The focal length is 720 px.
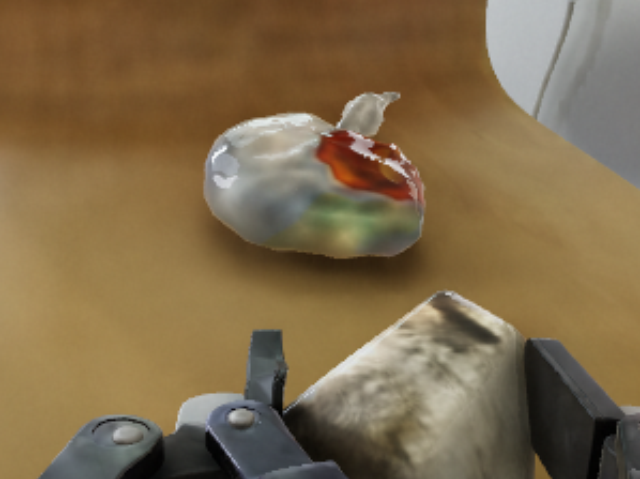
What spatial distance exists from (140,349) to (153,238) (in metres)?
0.072

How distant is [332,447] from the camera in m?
0.140

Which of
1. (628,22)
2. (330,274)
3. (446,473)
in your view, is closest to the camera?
(446,473)

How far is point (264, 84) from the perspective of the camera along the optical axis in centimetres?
40.7

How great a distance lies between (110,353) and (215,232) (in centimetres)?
9.1

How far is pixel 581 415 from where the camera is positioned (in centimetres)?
13.8

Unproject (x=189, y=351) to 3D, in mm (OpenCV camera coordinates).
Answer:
(-44, 37, 235)

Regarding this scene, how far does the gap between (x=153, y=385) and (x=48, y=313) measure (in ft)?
0.166

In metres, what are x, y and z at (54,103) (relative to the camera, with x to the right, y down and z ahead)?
(-0.139, -0.071, 0.363)

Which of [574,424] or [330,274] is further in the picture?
[330,274]

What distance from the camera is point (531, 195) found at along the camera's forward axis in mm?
346

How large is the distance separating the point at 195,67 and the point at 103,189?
10.9 centimetres

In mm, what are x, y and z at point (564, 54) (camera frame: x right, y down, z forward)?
(272, -209, 825)

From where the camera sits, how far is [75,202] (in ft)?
0.998

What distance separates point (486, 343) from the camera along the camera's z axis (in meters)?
0.164

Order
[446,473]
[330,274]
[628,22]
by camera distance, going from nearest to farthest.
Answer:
[446,473]
[330,274]
[628,22]

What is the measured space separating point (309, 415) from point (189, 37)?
0.973ft

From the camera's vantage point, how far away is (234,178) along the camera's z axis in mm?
284

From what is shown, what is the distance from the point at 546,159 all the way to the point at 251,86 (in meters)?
0.165

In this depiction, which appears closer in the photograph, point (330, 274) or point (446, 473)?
point (446, 473)

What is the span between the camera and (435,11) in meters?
0.448

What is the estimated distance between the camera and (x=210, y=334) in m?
0.245
